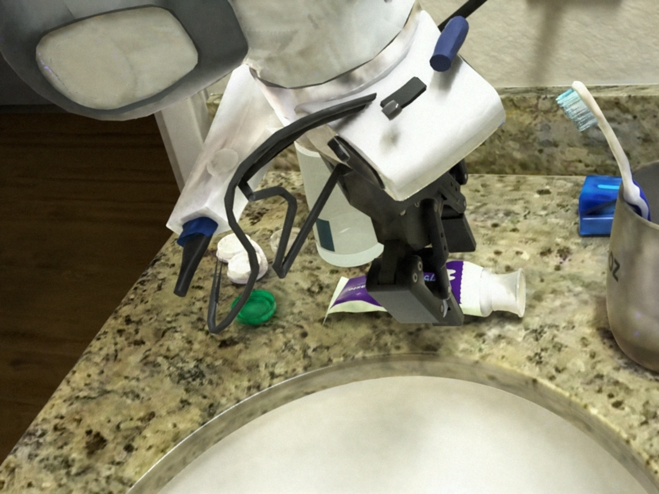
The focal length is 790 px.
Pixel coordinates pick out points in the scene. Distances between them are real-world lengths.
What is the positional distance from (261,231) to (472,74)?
36.2 centimetres

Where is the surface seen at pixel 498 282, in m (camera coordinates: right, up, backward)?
(0.113, -0.024, -0.533)

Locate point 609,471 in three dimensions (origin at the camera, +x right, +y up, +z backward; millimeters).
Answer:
(174, -140, -493)

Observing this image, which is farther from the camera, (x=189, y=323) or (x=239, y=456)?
(x=189, y=323)

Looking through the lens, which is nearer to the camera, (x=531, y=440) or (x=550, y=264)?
(x=531, y=440)

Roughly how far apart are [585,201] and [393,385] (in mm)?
207

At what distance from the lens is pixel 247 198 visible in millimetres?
360

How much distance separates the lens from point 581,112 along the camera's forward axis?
1.385ft

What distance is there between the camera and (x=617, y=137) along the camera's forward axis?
636 millimetres

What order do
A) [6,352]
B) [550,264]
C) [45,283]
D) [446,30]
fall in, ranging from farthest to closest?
[45,283] → [6,352] → [550,264] → [446,30]

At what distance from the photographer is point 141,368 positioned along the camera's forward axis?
0.57 metres

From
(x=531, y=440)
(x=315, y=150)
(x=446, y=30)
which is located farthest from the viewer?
(x=531, y=440)

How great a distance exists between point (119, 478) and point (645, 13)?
0.49 m

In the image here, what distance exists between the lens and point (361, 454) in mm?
571

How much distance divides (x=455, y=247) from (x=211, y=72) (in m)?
0.26

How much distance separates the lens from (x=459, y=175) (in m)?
0.52

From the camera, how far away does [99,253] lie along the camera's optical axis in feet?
7.30

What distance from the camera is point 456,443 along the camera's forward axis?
563 mm

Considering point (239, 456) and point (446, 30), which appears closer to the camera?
point (446, 30)

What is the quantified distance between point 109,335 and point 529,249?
32.6 centimetres

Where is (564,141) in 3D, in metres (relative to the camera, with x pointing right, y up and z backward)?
(0.193, 0.087, -0.652)

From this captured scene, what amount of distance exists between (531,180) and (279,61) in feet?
1.24

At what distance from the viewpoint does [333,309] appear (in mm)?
565
